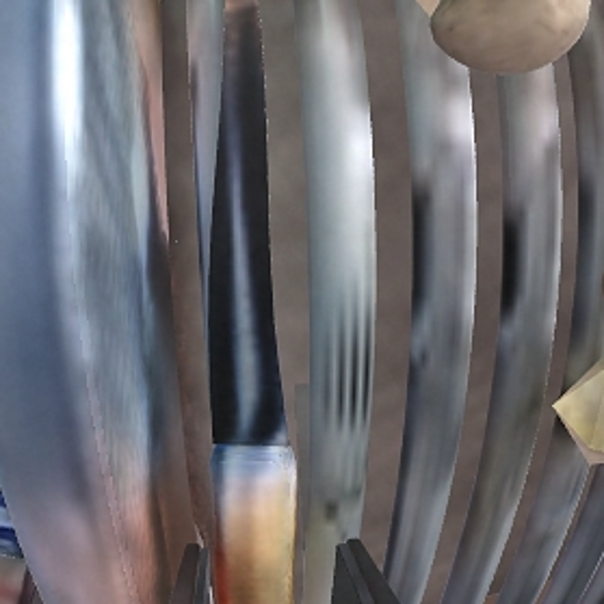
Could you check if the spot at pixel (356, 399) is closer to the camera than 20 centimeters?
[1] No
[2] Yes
[2] Yes
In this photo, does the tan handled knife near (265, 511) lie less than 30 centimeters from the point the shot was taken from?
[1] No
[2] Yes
[2] Yes
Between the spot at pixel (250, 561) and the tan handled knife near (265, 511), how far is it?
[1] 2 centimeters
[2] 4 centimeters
[1] 2 centimeters
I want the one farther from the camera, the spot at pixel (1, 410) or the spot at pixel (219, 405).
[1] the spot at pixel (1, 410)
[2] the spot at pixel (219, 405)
[2] the spot at pixel (219, 405)
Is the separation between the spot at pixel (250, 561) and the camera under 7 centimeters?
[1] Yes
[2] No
[2] No
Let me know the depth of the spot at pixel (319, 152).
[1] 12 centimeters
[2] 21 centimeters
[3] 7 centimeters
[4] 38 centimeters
[1] 12 centimeters
